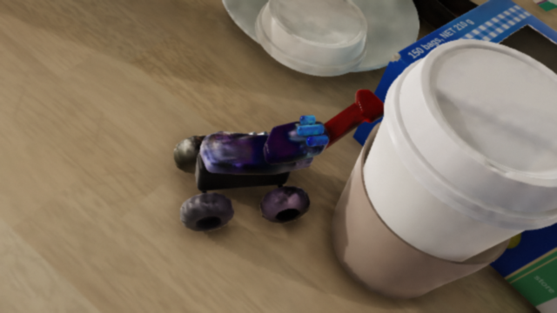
the toy truck at (238, 150) depth - 25.0 cm
camera range to the surface at (345, 171) - 31.5 cm
the surface at (49, 46) distance from viewpoint - 32.4 cm
direct distance the toy truck at (238, 150)–the surface at (506, 209) - 13.3 cm
viewer distance to the surface at (547, 202) - 16.9 cm
estimated depth of the surface at (506, 209) - 17.0 cm
nearer of the surface at (283, 263) and the surface at (137, 29) - The surface at (283, 263)
the surface at (556, 247) distance from lens - 24.9 cm
